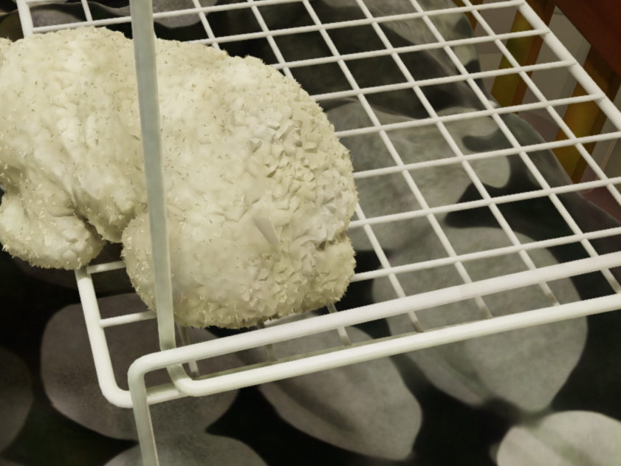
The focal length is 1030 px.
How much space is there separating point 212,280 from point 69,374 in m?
0.223

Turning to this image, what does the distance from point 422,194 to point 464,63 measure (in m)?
0.249

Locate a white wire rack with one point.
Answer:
(278, 334)

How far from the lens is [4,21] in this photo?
714 mm

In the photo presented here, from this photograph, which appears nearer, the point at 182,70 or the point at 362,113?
the point at 182,70

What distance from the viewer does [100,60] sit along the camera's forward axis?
35.5cm

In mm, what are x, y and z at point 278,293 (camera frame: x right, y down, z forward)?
(-10, 20, 336)

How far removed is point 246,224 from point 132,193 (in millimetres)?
41

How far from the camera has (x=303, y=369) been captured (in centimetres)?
35.0

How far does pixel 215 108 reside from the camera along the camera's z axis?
327mm

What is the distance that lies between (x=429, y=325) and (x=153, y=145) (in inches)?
12.28

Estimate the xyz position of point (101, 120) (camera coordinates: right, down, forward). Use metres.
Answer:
(-0.069, -0.037, 0.338)

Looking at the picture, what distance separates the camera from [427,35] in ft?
2.498

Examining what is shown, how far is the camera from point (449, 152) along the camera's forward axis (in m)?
0.629

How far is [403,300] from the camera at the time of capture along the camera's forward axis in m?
0.356

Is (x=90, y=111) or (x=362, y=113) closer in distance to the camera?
(x=90, y=111)

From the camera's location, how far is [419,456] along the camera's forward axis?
0.525m

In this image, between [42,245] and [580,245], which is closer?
[42,245]
